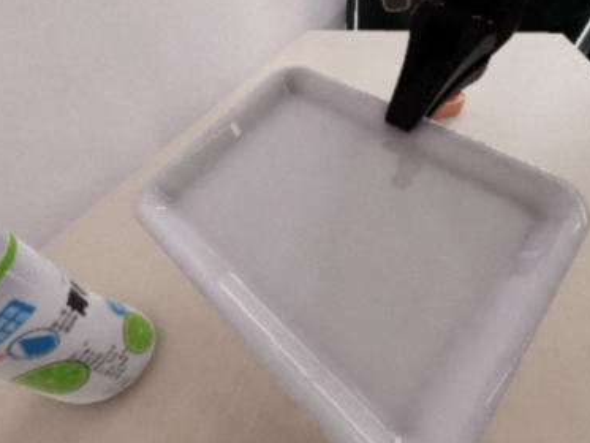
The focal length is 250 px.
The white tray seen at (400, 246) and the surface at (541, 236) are 7.9 cm apart.
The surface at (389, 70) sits 56.5 cm from the camera.
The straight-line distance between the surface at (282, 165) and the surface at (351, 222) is 7.6 cm.
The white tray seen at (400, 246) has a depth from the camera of 15.6 cm.
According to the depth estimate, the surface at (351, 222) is 17.0 cm from the camera.
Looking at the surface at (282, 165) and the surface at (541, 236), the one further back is the surface at (282, 165).
